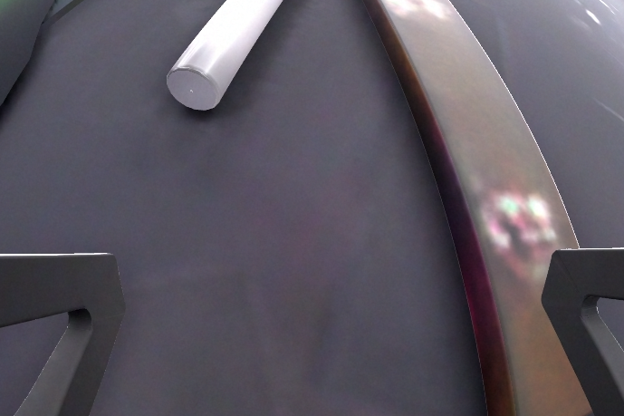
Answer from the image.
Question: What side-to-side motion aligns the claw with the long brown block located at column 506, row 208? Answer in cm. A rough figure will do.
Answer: right: 6 centimetres

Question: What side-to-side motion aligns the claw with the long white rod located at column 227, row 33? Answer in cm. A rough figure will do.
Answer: left: 4 centimetres

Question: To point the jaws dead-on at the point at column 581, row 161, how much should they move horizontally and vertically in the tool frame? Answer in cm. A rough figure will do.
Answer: right: 15 centimetres, up: 2 centimetres

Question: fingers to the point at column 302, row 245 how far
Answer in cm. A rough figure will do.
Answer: around 4 centimetres

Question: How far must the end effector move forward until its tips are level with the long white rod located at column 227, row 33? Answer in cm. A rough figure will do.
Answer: around 7 centimetres

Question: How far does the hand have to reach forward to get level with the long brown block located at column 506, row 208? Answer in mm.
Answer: around 41 millimetres

